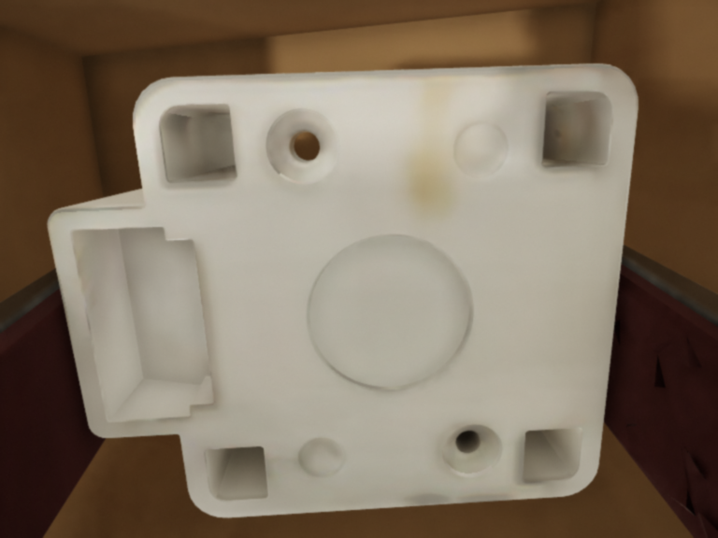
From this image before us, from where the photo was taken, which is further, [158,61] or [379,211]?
[158,61]

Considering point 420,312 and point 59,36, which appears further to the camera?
point 59,36

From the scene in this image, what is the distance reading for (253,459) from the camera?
74mm

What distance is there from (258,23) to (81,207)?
0.294 ft

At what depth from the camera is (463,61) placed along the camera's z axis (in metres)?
0.152

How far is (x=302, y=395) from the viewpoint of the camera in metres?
0.062

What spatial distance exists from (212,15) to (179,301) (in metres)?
0.076

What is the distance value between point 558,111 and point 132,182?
0.421 feet

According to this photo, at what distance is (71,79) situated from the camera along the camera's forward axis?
0.132 metres

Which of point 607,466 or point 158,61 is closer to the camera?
point 607,466

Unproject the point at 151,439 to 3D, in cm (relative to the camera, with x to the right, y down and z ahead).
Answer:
(-6.2, 5.1, 14.4)

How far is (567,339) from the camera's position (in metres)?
0.062

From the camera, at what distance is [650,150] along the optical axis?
0.130 m

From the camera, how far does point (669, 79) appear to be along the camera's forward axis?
12.3 centimetres

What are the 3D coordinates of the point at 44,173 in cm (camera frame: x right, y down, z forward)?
(-7.3, -2.2, 11.3)

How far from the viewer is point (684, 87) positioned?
0.118 meters

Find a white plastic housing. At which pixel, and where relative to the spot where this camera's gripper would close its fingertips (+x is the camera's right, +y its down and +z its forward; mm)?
(378, 329), offset (4, 1, -16)

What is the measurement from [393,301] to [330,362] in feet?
0.038
